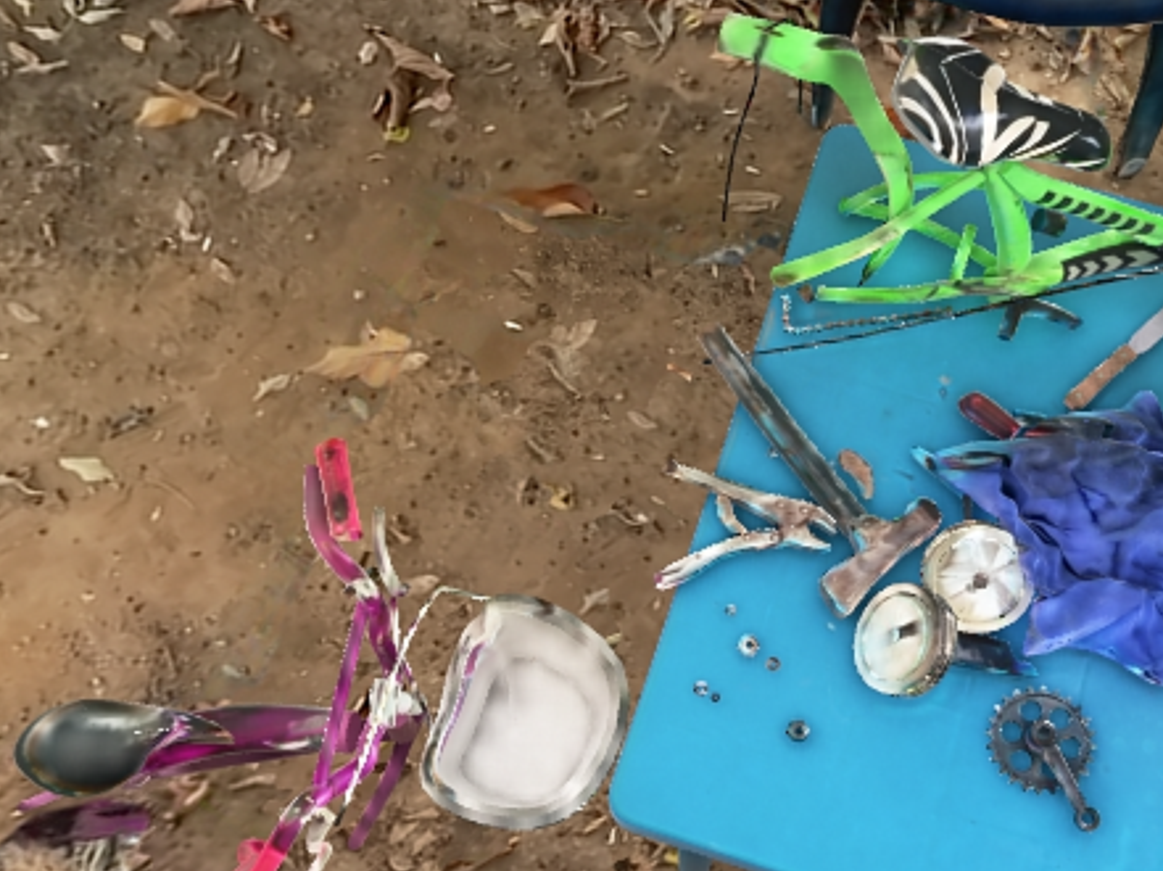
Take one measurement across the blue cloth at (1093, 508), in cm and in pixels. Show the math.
Real size ≈ 25.0 cm
Endpoints: (1066, 414), (1145, 680)
Apparent size = sqrt((1145 - 1066)^2 + (680 - 414)^2) = 277 px
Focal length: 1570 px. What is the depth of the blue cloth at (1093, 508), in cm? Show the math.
Distance from the camera = focal length * real size / apparent size = 1570 * 25.0 / 277 = 141.7 cm
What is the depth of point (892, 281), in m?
1.56
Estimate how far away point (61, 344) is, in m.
2.33
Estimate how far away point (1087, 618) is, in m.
1.36
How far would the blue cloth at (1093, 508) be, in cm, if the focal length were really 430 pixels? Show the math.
Distance from the camera = focal length * real size / apparent size = 430 * 25.0 / 277 = 38.8 cm
